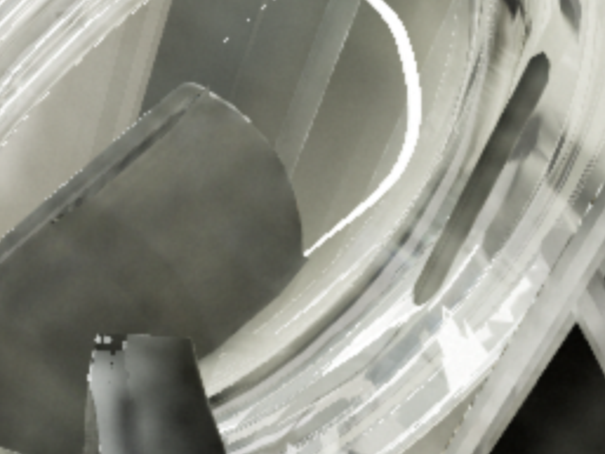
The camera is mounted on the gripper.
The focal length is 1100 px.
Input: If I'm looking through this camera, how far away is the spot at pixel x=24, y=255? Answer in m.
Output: 0.093 m
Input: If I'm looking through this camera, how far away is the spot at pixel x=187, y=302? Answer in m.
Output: 0.111 m
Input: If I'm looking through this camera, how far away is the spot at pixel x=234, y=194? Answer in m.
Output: 0.106 m
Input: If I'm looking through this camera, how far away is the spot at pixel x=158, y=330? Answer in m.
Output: 0.112 m
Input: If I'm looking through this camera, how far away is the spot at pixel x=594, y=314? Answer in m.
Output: 0.123 m
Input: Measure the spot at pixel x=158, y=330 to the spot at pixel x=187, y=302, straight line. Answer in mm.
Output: 4 mm
